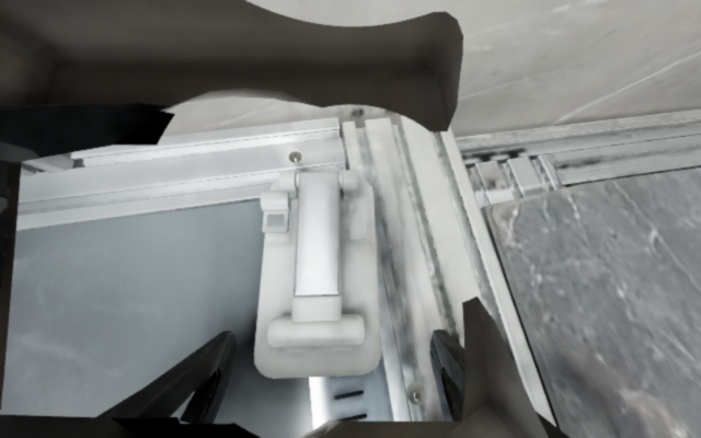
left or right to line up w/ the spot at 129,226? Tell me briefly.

My answer: left.

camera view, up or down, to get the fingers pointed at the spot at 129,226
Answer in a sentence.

Go up.

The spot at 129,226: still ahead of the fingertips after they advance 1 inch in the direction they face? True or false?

True

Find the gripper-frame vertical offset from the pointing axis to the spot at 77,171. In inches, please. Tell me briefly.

2.6 inches up relative to the gripper axis.

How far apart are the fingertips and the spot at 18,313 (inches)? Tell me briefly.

Around 7.1 inches, I'd say.

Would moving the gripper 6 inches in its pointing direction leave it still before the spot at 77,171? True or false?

False

